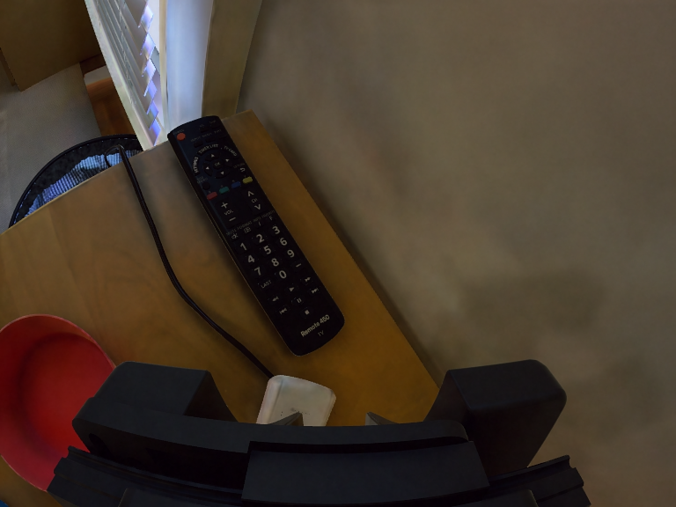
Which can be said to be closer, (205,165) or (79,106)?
(205,165)

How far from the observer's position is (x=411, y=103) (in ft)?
0.605

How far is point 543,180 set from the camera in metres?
0.144

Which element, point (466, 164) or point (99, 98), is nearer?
point (466, 164)

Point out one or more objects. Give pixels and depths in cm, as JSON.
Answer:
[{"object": "black power cord", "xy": [266, 372], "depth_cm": 22.2}, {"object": "white remote", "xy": [298, 393], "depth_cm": 20.3}, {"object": "black remote", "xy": [214, 164], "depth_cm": 23.7}]

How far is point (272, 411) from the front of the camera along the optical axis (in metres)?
0.196

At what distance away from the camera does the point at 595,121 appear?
0.350ft

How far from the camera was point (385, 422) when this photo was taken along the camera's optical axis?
10.8 centimetres

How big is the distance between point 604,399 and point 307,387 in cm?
21.7

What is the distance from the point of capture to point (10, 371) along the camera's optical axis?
137 mm

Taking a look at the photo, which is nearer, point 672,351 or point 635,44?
point 635,44

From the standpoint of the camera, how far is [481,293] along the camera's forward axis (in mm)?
219

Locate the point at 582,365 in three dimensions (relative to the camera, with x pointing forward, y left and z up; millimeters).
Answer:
(169, -167, -77)

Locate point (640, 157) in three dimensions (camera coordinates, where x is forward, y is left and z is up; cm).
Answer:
(9.6, -13.5, 4.3)

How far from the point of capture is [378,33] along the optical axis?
171 millimetres

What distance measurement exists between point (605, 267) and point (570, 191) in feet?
0.153

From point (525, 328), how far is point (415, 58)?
19.2 cm

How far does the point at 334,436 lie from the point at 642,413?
0.250 metres
